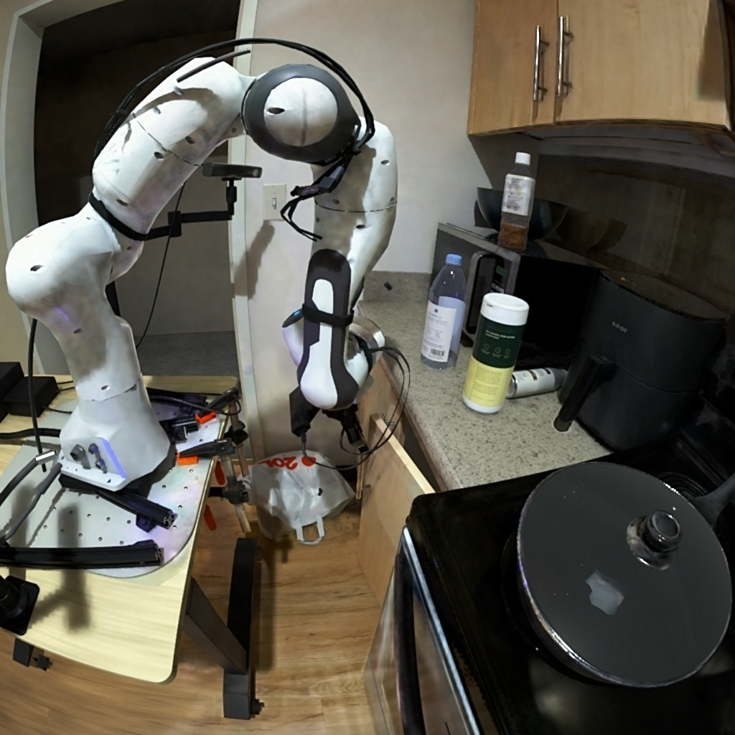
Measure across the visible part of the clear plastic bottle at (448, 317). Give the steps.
Physical size ≈ 8.0 cm
Edge pixels: (426, 314), (463, 320)
Size in the image = √((463 − 426)² + (320 − 314)²) = 37 px
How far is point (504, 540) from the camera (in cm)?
35.3
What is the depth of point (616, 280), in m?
0.531
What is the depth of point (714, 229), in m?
0.471
